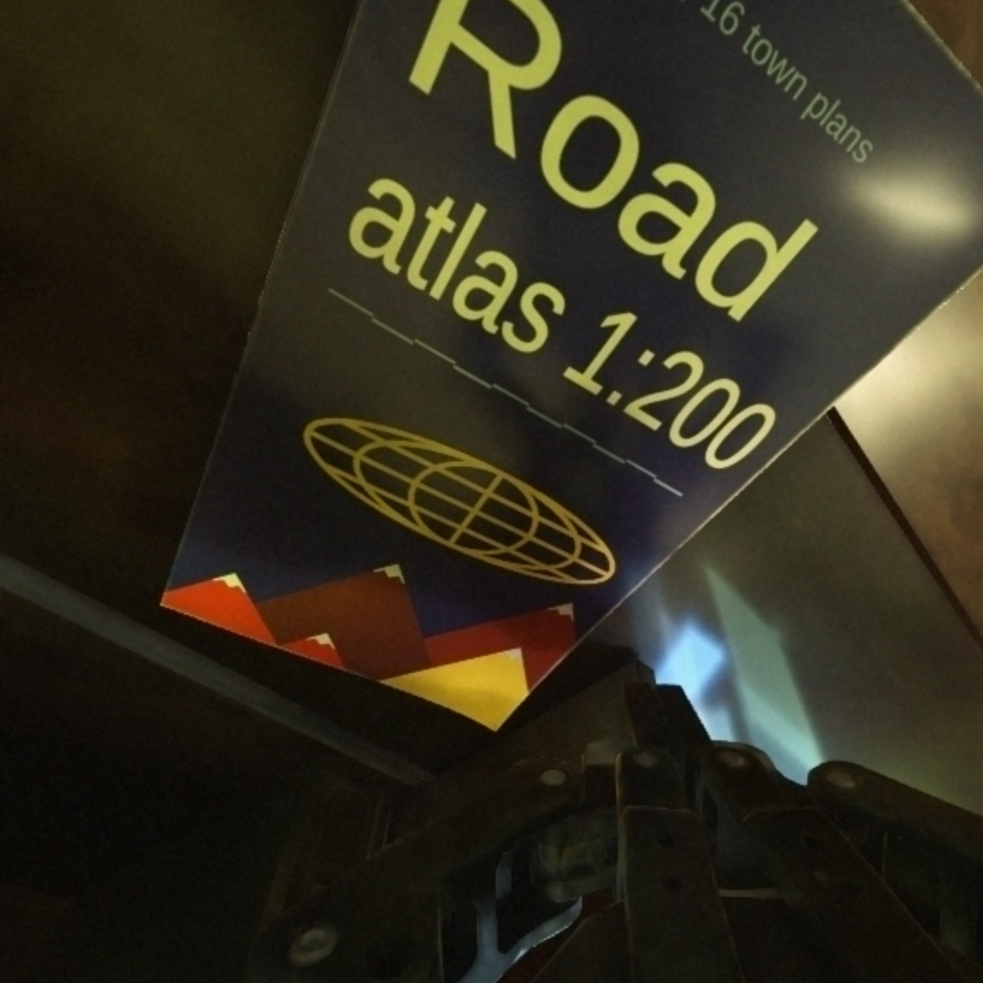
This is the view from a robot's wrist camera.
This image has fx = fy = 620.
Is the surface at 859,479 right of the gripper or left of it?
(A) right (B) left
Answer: A
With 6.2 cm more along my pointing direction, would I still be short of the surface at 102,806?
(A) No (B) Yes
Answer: B
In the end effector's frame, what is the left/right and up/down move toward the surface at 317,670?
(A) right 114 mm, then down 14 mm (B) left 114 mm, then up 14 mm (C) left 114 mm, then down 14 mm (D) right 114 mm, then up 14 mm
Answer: C
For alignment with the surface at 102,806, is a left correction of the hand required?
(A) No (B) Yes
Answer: B
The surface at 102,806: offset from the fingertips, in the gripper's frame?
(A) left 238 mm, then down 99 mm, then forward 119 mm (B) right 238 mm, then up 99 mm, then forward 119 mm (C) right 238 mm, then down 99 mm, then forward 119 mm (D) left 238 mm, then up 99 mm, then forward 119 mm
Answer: A
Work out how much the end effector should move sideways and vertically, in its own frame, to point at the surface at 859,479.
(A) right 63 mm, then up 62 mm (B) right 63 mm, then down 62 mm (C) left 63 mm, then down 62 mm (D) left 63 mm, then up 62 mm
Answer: A
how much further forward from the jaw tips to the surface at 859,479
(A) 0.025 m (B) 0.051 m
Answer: A
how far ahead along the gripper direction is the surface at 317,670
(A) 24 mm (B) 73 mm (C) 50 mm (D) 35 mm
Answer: B
